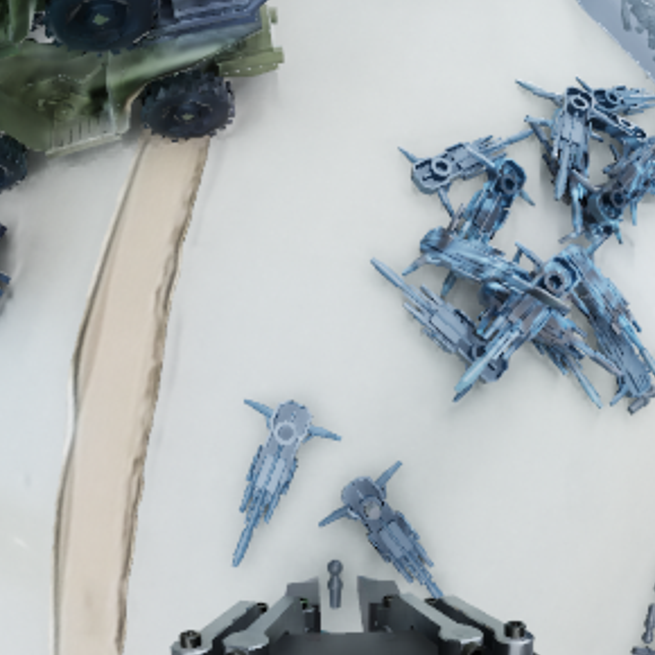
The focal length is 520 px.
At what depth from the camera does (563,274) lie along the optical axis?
21.8cm

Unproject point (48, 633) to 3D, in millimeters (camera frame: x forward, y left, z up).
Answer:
(201, 145, -148)

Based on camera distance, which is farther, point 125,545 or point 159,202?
point 159,202

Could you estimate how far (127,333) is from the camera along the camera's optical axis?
0.768 ft

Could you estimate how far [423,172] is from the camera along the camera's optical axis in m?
0.25

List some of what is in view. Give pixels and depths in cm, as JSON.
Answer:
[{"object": "heaped toy gun", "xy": [525, 310], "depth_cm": 21.2}]

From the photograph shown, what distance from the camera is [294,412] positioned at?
22.0 cm

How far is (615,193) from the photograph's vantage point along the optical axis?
23.1 cm

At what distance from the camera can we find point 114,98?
217 millimetres

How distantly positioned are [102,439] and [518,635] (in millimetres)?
198

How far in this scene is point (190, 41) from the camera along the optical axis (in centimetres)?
19.7

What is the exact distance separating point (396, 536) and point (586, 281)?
150 mm

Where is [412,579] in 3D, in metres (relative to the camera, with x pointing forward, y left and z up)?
(0.209, -0.039, -0.111)

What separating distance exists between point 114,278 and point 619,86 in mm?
310

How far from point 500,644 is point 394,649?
28mm

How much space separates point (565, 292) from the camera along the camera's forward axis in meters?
0.21
